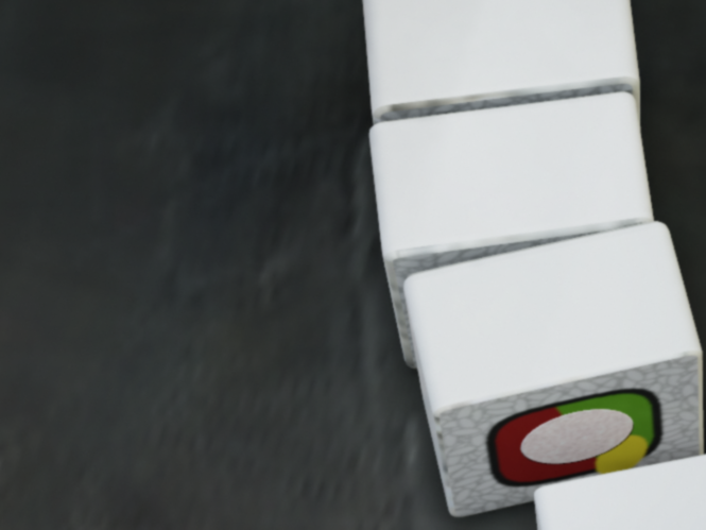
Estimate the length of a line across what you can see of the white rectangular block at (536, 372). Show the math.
Real span ≈ 3.8 cm
Edge pixels: (422, 398), (697, 336)
Span in the image = √((697 - 422)² + (398 - 336)²) = 282 px
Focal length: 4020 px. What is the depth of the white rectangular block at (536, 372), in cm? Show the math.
Distance = focal length · real span / span in the image = 4020 · 3.8 / 282 = 54.2 cm
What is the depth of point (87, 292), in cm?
59.5
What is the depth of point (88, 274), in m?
0.597
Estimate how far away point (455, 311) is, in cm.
54.5
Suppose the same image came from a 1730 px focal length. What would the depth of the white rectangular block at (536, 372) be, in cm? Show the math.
Distance = focal length · real span / span in the image = 1730 · 3.8 / 282 = 23.3 cm
